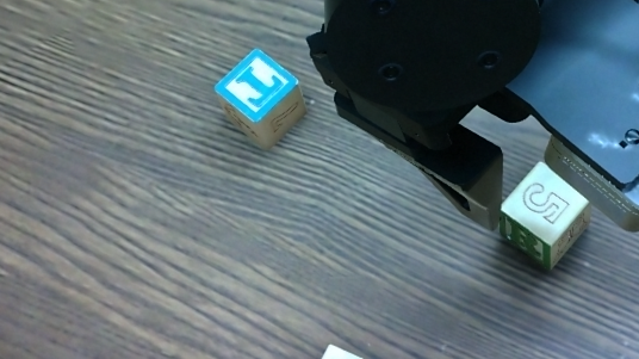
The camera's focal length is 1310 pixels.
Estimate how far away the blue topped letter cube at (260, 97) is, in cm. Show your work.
Physical size: about 4.2 cm
Edge pixels: (232, 69), (291, 128)
Size in the image = sqrt((291 - 232)^2 + (128 - 69)^2) = 83 px
Distance = focal length * physical size / size in the image = 1310 * 4.2 / 83 = 66.3 cm
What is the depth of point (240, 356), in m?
0.59
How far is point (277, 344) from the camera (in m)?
0.59
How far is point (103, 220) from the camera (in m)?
0.63
